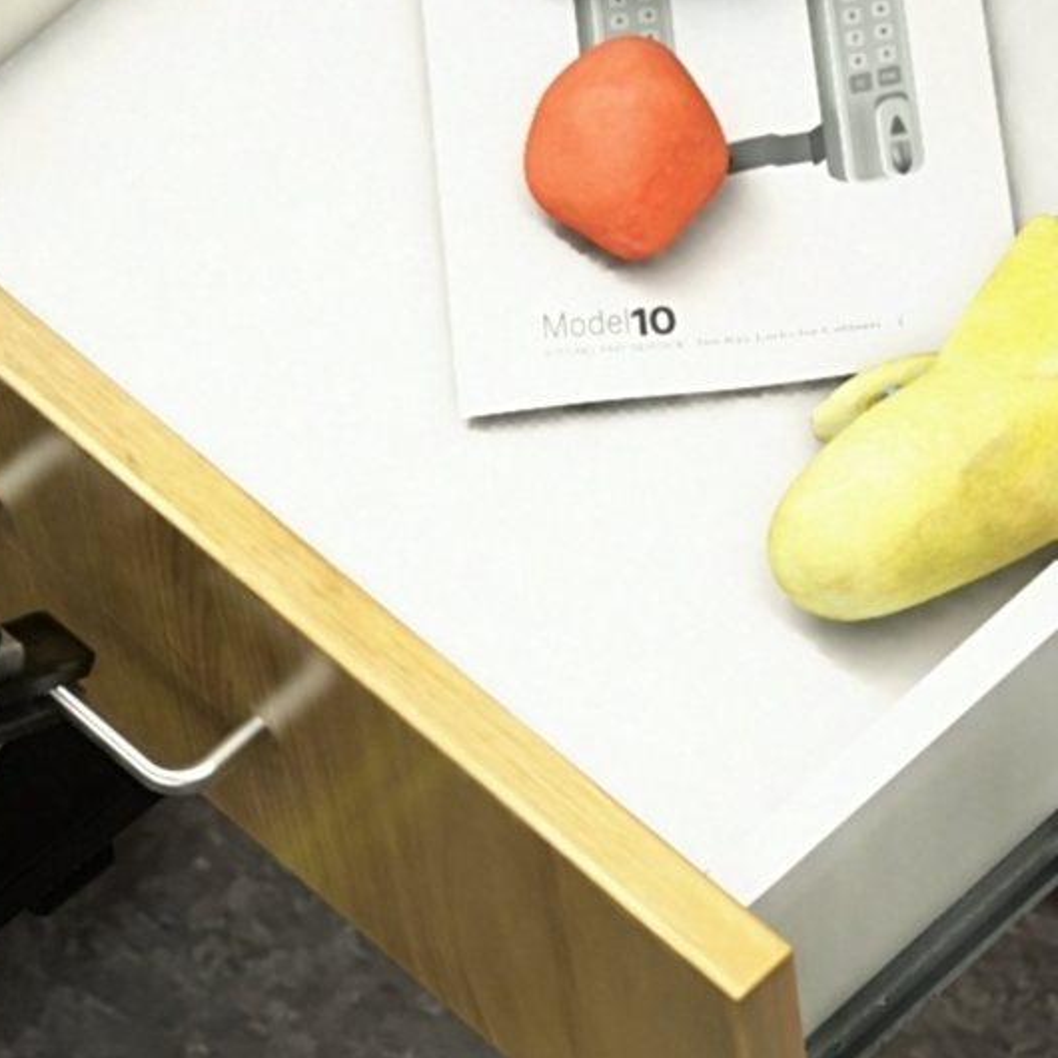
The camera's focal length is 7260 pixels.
Could you tell me whether the orange-red toy at (x=627, y=140) would fit into a gap 0.07 ft wide? Return JSON.

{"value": false}

